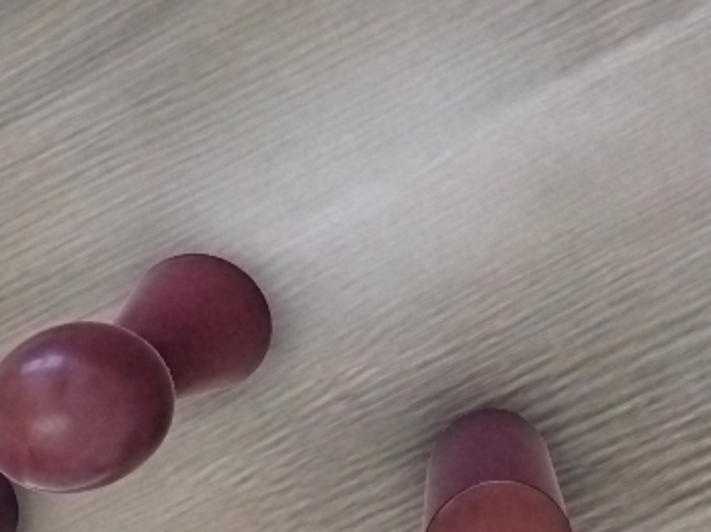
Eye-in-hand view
The image puts the red cylinder at 482,500 at a depth of 0.138m.
The spot at pixel 658,291 sits 0.162m from the camera.
Measured from the camera, the spot at pixel 515,41 is 0.157m away.
The spot at pixel 703,84 has a depth from the camera of 0.152m.
Relative to the camera, the spot at pixel 386,328 sits at a depth of 0.176m.
distance from the red cylinder at 482,500 to the spot at pixel 693,506 is roughly 0.079m
